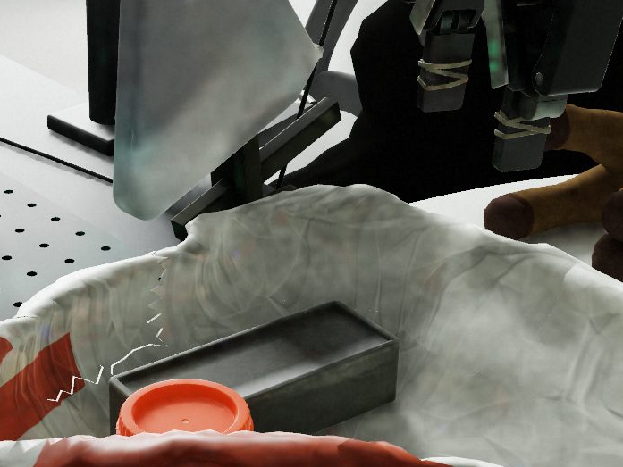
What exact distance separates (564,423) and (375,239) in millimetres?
144

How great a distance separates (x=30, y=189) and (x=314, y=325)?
1.087 ft

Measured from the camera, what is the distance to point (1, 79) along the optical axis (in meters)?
1.16

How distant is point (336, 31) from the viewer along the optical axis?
161.7cm

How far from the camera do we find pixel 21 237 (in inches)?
35.01

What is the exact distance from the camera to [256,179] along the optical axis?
2.813 feet

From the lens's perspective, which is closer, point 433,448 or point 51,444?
point 51,444

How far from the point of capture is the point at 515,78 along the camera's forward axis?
621mm

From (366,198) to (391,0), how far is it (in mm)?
732

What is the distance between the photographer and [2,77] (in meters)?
1.16

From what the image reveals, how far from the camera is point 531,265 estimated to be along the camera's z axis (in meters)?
0.70

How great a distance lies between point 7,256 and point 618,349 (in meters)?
0.37

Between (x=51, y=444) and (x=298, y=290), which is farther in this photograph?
(x=298, y=290)

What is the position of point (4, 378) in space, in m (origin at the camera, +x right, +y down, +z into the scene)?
(-0.126, 0.059, 0.618)

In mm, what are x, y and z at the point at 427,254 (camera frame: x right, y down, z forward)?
(57, 10, 729)

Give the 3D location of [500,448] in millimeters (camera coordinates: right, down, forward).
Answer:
(82, 94, 647)

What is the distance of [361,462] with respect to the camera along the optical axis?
1.380 ft

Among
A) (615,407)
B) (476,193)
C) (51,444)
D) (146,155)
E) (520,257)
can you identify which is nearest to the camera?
(51,444)

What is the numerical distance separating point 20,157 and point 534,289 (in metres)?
0.45

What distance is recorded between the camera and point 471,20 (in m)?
0.69

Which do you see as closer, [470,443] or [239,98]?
[470,443]

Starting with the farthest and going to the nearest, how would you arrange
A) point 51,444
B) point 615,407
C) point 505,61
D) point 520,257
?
point 520,257
point 615,407
point 505,61
point 51,444

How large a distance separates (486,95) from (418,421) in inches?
29.05
